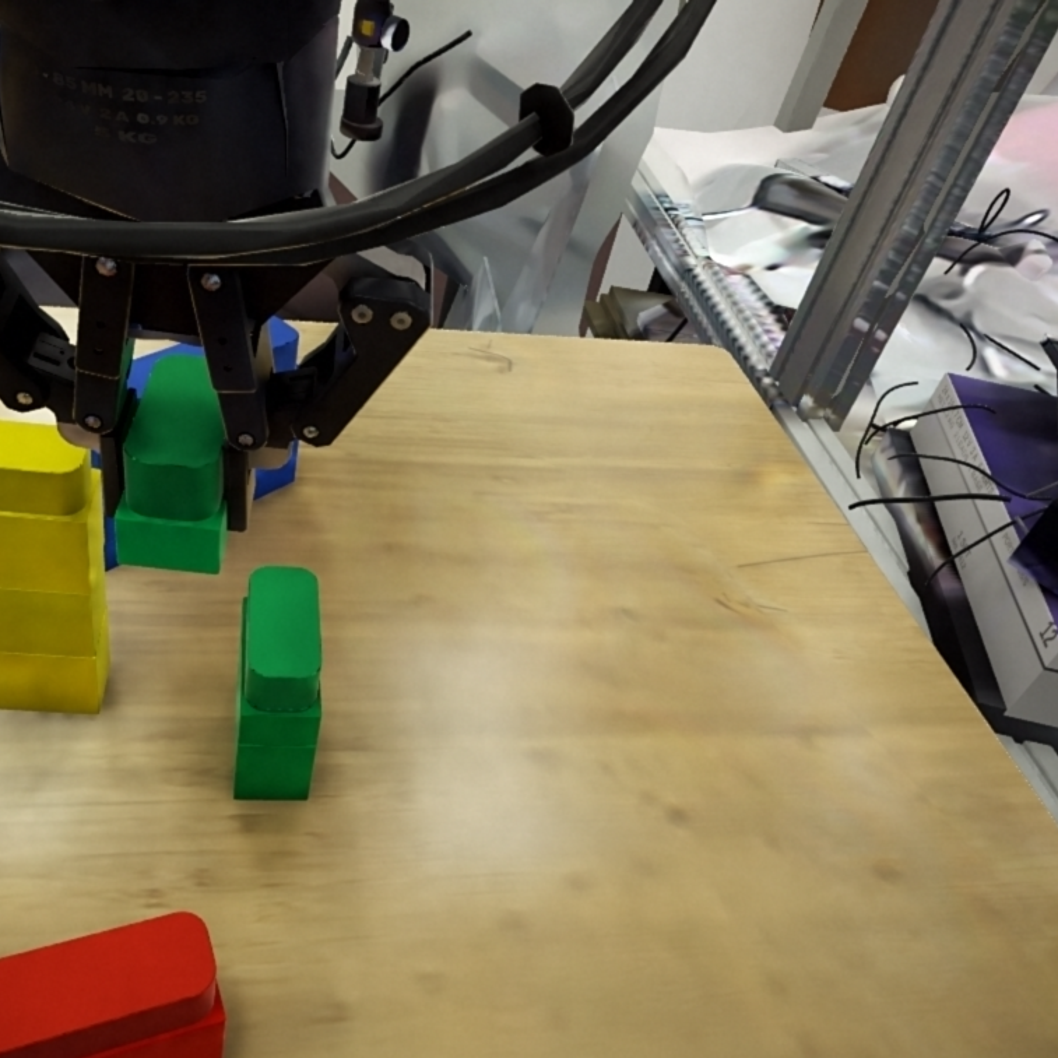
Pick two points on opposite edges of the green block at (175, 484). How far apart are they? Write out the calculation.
True size: about 7.2 cm
Opposite edges: (166, 568), (190, 355)
Size in the image = sqrt((190 - 166)^2 + (568 - 355)^2) = 214 px
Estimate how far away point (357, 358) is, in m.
0.268
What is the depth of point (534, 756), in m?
0.469
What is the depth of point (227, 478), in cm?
30.8
